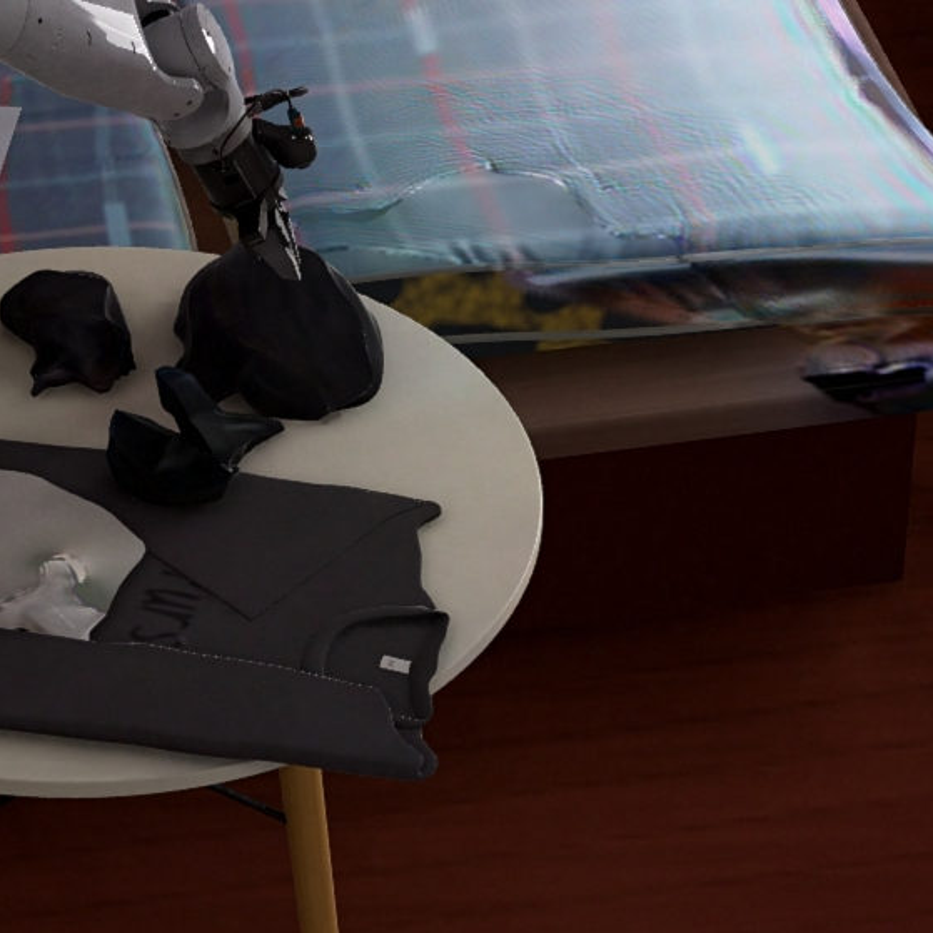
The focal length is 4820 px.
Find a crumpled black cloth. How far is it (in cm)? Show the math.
Pixel: (84, 321)
Edge pixels: (33, 347), (123, 309)
Size in the image = sqrt((123 - 33)^2 + (347 - 309)^2) = 98 px
Real size ≈ 9.8 cm
Depth = focal length * real size / size in the image = 4820 * 9.8 / 98 = 482.0 cm
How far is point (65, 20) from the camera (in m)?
4.248
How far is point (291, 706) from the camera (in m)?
4.114
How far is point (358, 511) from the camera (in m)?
4.349
